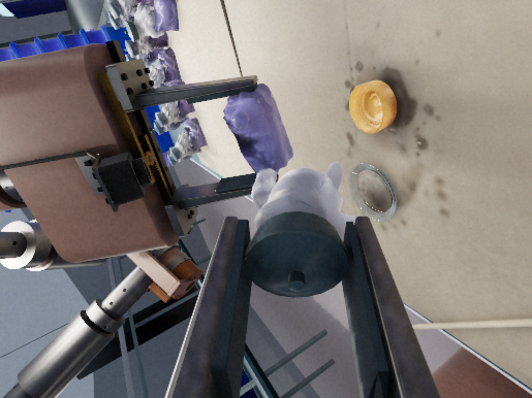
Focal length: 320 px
Tell me how much farther the gripper must advance to line up with the yellow bottle cap located at x=375, y=106. Measure in m.
=> approx. 0.143 m
Where is the yellow bottle cap located at x=375, y=106 left-right relative to the gripper fingers, and how far? Measure in m.
=> right by 0.057 m
How close are the fingertips to the cream-white stick, distance-wise? Measure in m.
=> approx. 0.174 m
0.09 m forward along the gripper axis — would that still leave it short of the clear round lid located at x=372, y=180? (yes/no)
=> yes
How far laterally do the gripper fingers have to travel to be aligned with the clear round lid located at x=372, y=180? Measure in m.
=> right by 0.064 m
